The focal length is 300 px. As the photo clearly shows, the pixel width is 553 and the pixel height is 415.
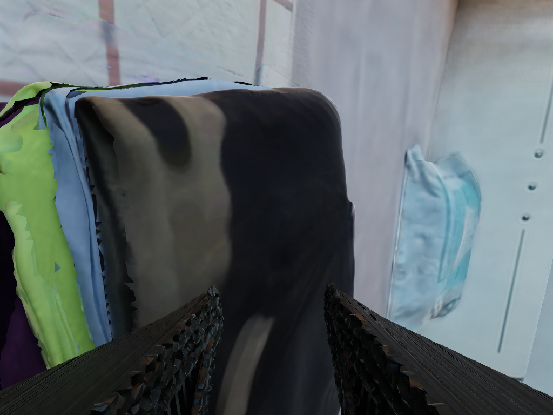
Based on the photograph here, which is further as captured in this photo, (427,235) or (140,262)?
(427,235)

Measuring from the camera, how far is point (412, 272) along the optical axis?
1096 mm

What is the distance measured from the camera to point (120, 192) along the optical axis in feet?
0.404

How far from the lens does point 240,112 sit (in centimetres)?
16.4

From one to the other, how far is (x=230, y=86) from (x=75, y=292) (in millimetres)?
144

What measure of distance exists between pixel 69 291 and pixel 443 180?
3.812 feet

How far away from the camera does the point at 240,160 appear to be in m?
0.159

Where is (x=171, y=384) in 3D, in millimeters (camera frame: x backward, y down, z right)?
(-63, 37, -22)

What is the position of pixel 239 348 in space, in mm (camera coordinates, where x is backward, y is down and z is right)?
(-180, 84, -22)

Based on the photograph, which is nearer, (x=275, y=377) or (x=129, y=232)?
(x=129, y=232)

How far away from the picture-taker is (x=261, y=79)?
360 mm

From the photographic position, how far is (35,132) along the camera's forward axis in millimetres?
129

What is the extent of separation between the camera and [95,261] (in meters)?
0.143

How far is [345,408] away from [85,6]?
271mm

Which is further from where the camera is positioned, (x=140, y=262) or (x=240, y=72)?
(x=240, y=72)

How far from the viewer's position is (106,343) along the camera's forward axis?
62 mm

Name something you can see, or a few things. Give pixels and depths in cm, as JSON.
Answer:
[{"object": "blue pillow", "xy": [445, 185], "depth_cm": 106.4}]

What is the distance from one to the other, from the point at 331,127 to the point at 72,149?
17.5 cm
